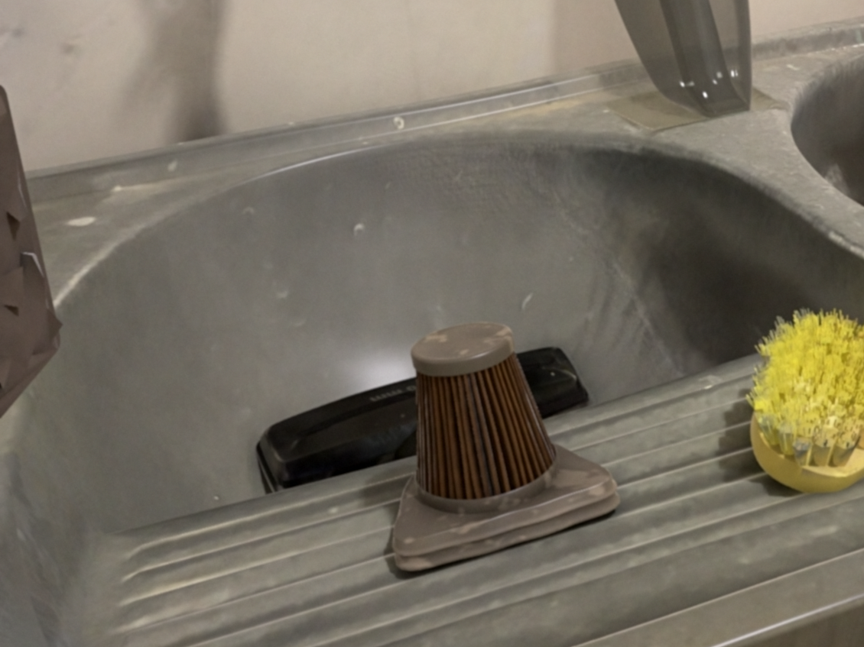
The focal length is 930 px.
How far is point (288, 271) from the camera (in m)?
0.726
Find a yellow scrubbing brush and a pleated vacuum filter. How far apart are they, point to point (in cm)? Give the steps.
Yellow scrubbing brush: pixel (801, 396), depth ~ 43.2 cm
Pleated vacuum filter: pixel (469, 473), depth ~ 42.2 cm
Offset across the image ~ 15.8 cm
Depth offset = 43.2 - 42.2 = 1.0 cm
Total distance = sqrt(offset across the image**2 + depth offset**2) = sqrt(15.8**2 + 1.0**2) = 15.8 cm
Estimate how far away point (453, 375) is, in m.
0.412
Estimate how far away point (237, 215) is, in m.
0.691
